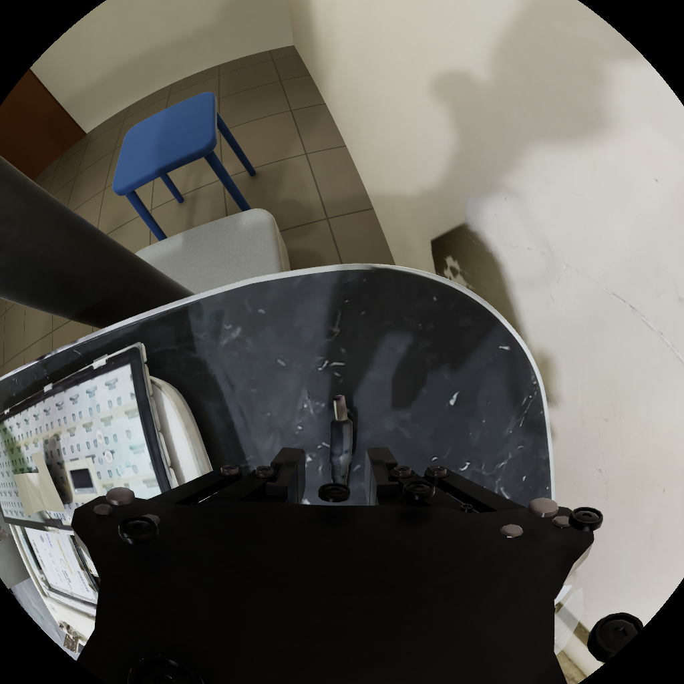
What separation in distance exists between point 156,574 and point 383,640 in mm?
28

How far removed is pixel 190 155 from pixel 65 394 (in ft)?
2.080

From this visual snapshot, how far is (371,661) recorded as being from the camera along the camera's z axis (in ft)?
0.047

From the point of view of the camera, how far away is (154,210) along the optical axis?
97.8 centimetres

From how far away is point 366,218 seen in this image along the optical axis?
3.133 feet

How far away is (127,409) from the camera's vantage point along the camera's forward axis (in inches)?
4.21

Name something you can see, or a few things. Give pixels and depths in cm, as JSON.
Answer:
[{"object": "dark tapered cylinder", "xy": [338, 439], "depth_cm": 12.4}, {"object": "blue plastic stool", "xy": [184, 129], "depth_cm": 51.1}]

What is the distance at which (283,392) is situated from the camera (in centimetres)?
13.7

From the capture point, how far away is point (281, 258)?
67.5 centimetres

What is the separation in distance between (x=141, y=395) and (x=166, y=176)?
1082 millimetres

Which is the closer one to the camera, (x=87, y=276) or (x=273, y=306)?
(x=273, y=306)

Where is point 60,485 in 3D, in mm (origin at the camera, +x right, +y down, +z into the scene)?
(-172, 88, 98)

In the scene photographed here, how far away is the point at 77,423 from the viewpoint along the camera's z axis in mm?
105

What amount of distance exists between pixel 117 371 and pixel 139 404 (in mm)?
22

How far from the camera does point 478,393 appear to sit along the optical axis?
13.6cm

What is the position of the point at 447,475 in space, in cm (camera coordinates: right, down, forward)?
(2.8, 3.6, 6.8)

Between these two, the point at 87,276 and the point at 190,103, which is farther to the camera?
the point at 190,103
